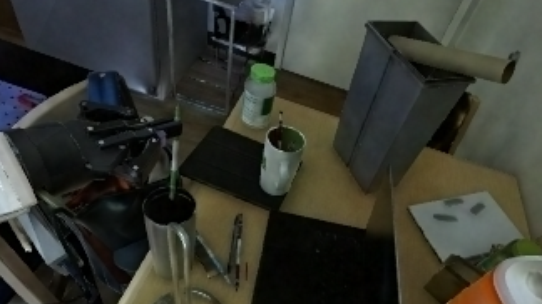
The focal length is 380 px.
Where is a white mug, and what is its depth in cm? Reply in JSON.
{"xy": [280, 164], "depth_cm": 78.5}
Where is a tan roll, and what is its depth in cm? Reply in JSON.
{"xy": [472, 59], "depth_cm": 72.8}
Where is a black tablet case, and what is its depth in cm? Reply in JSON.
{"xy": [231, 164], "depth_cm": 91.9}
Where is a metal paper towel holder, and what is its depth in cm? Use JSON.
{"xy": [169, 229], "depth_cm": 44.3}
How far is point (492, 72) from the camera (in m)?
0.703
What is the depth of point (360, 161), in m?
0.959
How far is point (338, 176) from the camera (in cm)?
100.6
